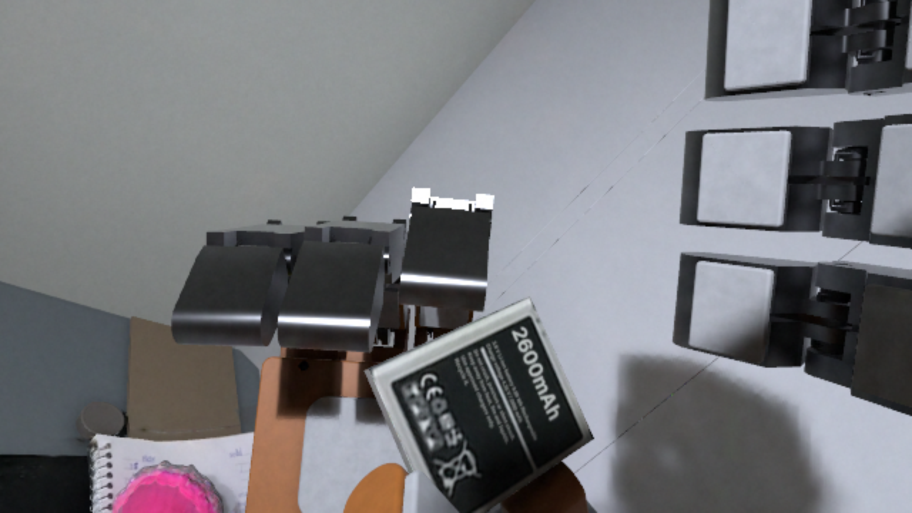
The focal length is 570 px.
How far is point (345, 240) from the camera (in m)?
0.220
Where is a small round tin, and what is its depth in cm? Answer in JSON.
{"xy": [96, 423], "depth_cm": 49.1}
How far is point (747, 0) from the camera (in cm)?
15.2
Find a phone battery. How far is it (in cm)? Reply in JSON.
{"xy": [498, 372], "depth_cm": 18.6}
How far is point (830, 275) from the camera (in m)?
0.152
